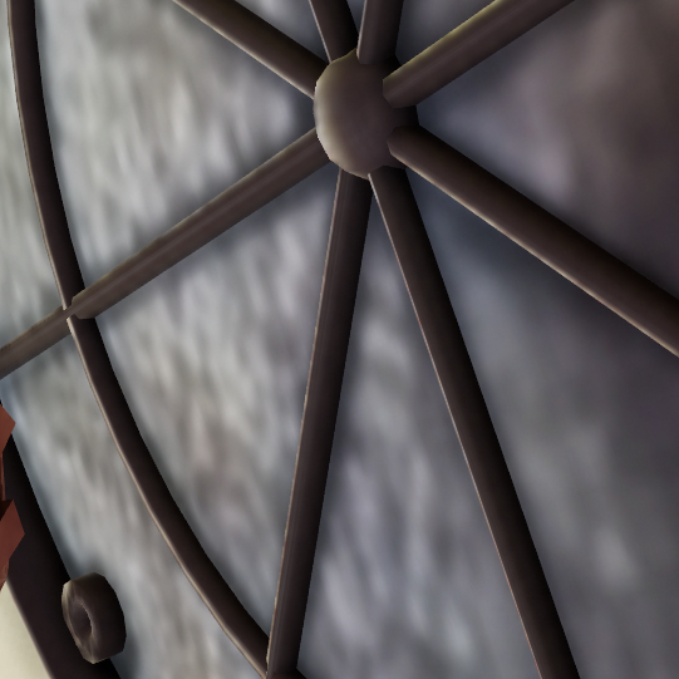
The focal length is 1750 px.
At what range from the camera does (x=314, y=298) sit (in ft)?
0.46

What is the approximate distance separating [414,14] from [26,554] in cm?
9.0

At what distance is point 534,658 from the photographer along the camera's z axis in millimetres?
123

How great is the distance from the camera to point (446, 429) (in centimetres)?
12.9

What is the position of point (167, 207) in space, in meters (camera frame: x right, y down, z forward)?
(-0.015, -0.012, 0.155)

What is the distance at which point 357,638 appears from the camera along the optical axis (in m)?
0.14

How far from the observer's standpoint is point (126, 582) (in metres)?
0.18

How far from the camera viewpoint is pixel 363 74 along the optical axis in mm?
123

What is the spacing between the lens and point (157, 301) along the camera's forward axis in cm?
16.0

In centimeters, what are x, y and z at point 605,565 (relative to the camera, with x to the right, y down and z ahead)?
(1.8, 1.5, 11.8)

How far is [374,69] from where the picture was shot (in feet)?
0.41

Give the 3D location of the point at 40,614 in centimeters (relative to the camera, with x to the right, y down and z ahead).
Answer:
(-3.1, 2.9, 18.7)

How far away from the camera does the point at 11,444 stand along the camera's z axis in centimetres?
19.3

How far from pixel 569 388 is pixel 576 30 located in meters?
0.02
